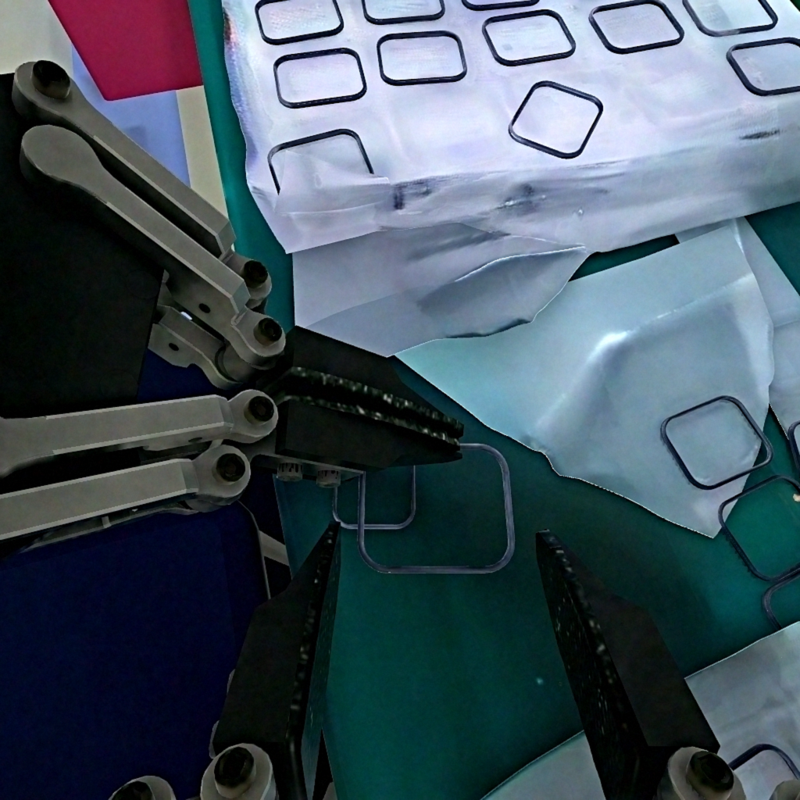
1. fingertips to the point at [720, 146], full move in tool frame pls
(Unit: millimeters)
149 millimeters right; 93 millimeters up; 175 millimeters forward
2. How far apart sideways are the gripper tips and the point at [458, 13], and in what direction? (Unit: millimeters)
21 millimeters right
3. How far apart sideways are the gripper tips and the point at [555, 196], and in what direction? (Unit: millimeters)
67 millimeters right
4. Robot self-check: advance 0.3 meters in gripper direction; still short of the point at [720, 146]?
no
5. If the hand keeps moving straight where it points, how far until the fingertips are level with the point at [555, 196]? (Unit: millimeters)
approx. 164 millimeters
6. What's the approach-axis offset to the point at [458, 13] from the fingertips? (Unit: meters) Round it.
approx. 0.23 meters
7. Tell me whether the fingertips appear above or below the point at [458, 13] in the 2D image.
below
